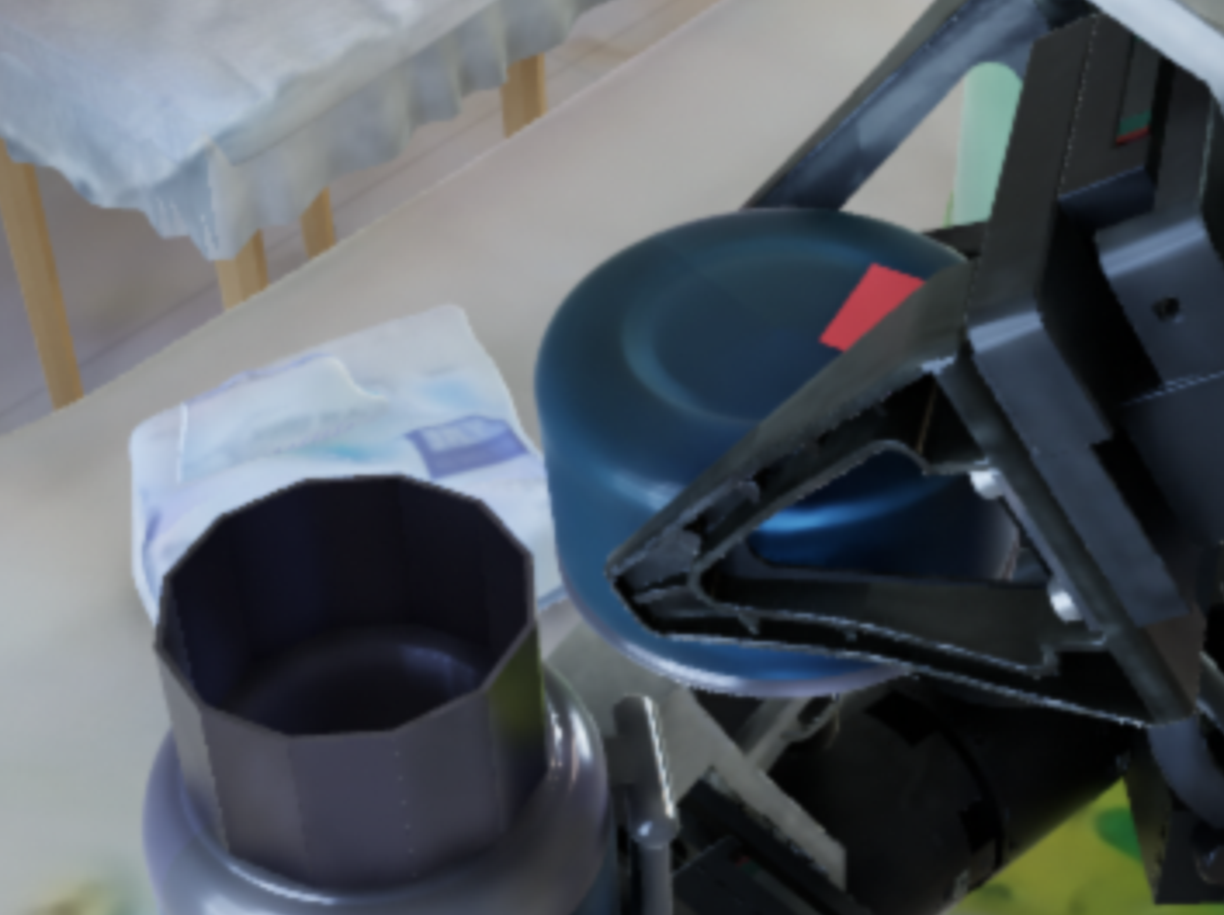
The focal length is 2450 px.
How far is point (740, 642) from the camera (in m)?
0.335
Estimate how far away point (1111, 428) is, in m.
0.279
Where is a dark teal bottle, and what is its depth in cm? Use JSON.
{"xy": [424, 764], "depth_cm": 39.4}
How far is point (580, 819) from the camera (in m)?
0.428
